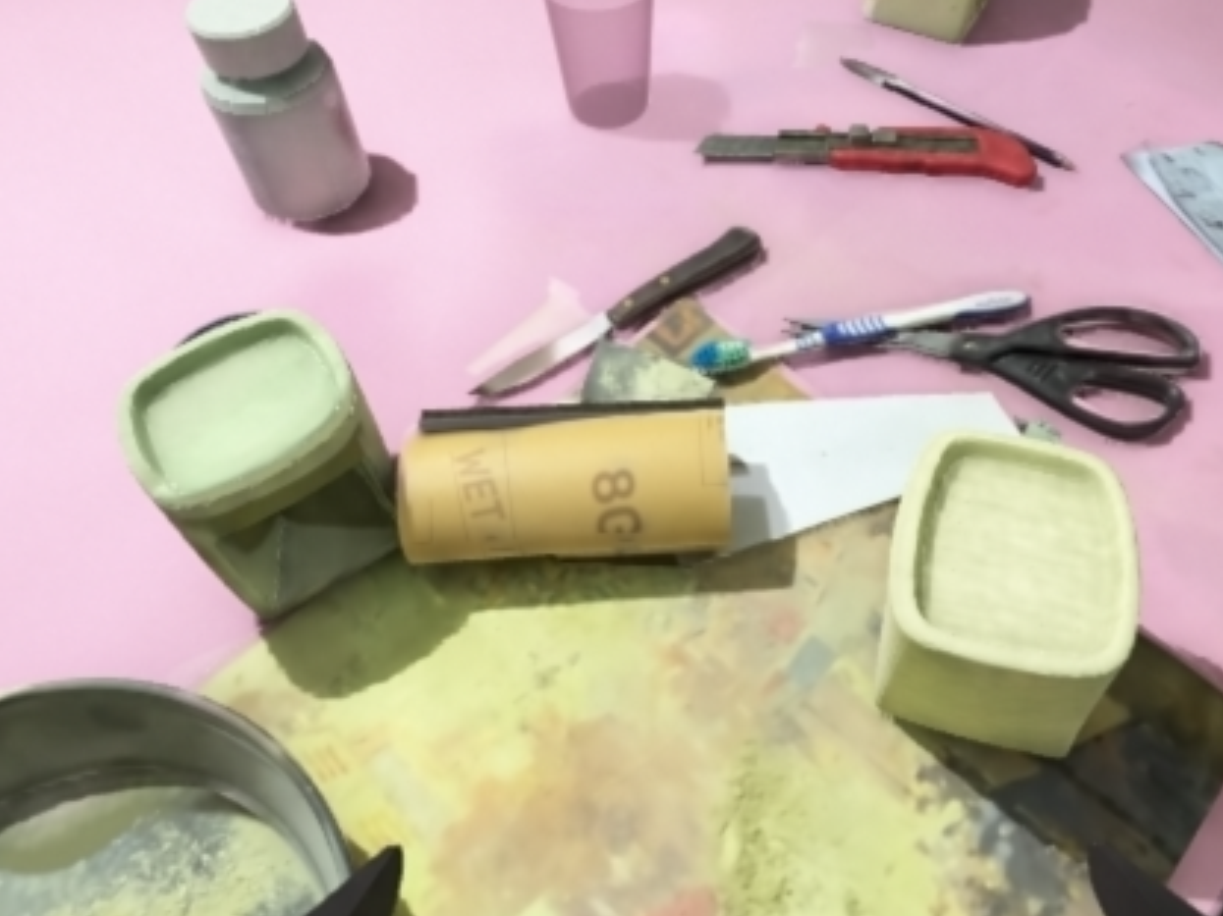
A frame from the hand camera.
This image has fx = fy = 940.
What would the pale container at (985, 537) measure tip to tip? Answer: ~4.5 inches
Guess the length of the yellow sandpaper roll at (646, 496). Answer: ~5.1 inches
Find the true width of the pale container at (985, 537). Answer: ~3.0 inches
